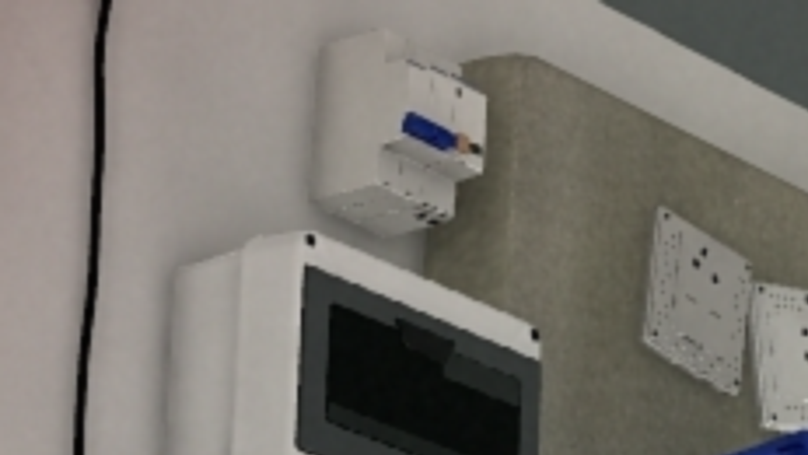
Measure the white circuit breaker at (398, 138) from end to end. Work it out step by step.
Actual size: about 10.7 cm
Endpoints: (392, 234), (405, 38)
Apparent size = sqrt((405 - 392)^2 + (234 - 38)^2) = 196 px
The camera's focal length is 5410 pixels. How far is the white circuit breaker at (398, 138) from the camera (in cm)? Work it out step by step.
Distance from the camera = focal length * actual size / apparent size = 5410 * 10.7 / 196 = 295.3 cm
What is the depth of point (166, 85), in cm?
283.9
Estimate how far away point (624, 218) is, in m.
3.038
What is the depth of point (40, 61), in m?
2.764
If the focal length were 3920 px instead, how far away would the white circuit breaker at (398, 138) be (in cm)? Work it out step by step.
Distance from the camera = focal length * actual size / apparent size = 3920 * 10.7 / 196 = 214.0 cm
